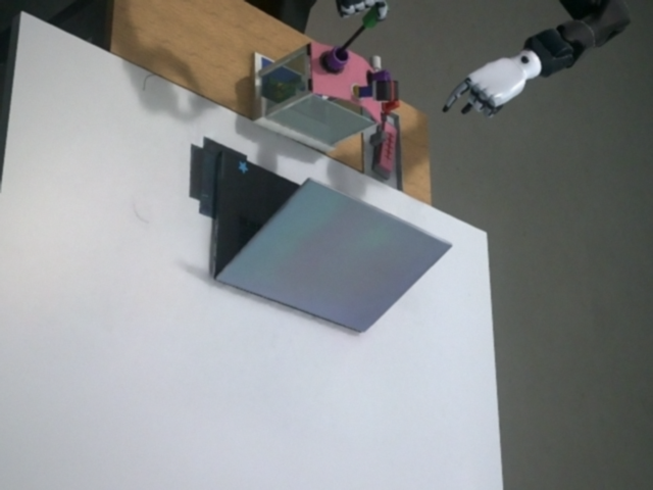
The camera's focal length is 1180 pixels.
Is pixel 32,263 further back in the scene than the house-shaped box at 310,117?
No

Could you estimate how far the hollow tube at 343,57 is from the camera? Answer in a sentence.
It's 2.14 metres away.

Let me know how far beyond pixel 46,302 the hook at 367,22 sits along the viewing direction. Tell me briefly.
Around 0.27 metres, I think.

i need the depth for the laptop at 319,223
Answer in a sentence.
The depth is 1.99 metres.

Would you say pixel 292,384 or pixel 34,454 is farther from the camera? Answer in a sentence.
Pixel 292,384, it's more distant.

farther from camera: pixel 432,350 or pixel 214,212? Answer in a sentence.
Pixel 432,350 is deeper.

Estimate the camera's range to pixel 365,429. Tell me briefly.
About 2.19 metres.

